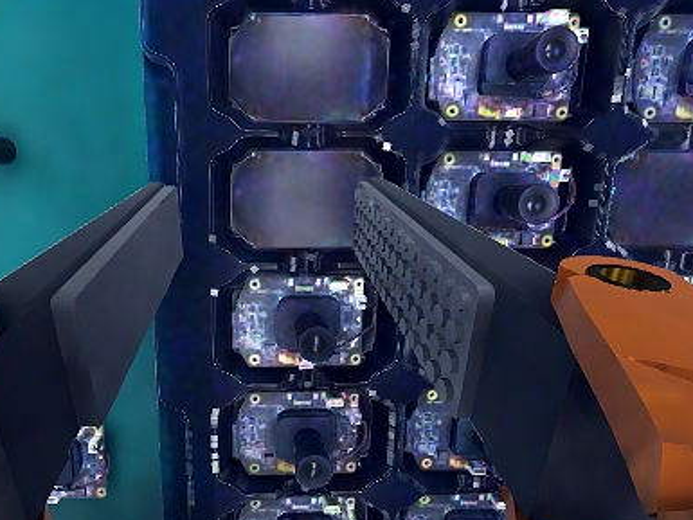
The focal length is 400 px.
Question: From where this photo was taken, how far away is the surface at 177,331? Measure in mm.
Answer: 150 mm.

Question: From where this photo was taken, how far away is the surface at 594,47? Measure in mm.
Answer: 175 mm.

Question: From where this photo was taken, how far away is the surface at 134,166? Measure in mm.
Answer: 149 mm.

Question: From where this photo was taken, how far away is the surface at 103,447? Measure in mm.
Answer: 165 mm.

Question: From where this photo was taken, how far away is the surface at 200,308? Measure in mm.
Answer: 150 mm.

